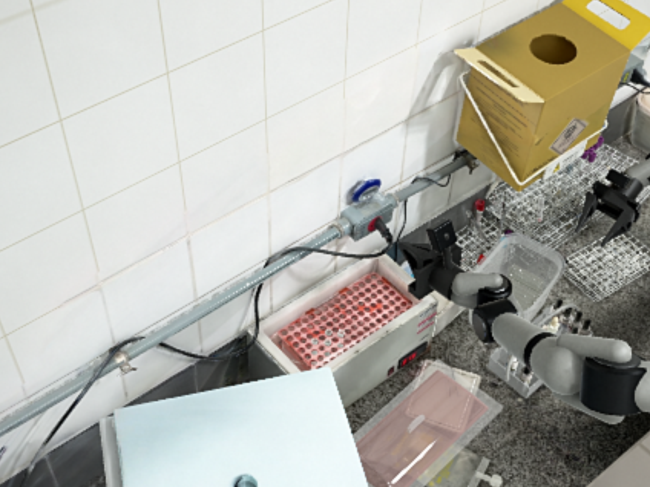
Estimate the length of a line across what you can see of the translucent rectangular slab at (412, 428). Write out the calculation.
Actual size: about 16.8 cm
Opposite edges: (387, 403), (447, 463)
Size in the image = sqrt((447 - 387)^2 + (463 - 403)^2) = 85 px
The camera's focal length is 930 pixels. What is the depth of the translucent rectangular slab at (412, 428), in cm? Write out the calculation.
Distance from the camera = focal length * actual size / size in the image = 930 * 16.8 / 85 = 183.8 cm
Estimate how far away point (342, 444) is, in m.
1.39
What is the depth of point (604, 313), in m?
1.99
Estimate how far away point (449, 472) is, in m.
1.71
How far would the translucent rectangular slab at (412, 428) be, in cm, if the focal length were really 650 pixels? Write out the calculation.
Distance from the camera = focal length * actual size / size in the image = 650 * 16.8 / 85 = 128.5 cm
